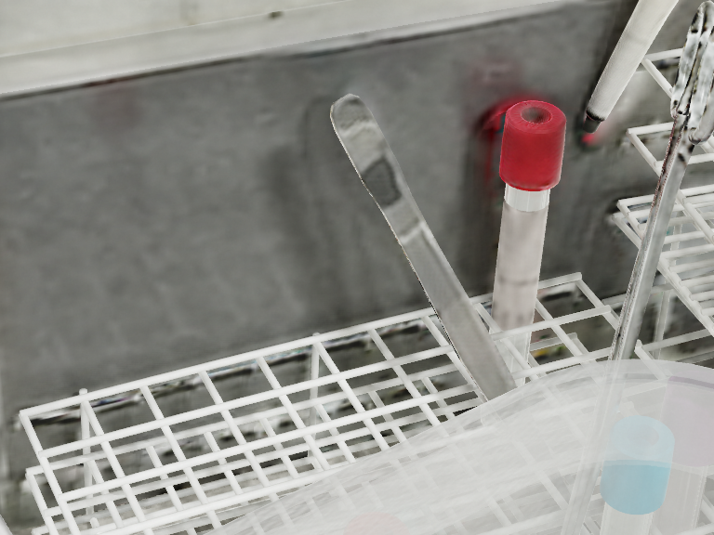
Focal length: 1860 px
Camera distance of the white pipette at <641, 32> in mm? 498
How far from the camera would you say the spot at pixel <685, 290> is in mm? 511
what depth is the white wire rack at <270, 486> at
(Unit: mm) 477
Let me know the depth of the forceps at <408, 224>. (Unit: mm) 467
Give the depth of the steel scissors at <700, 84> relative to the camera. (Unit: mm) 435
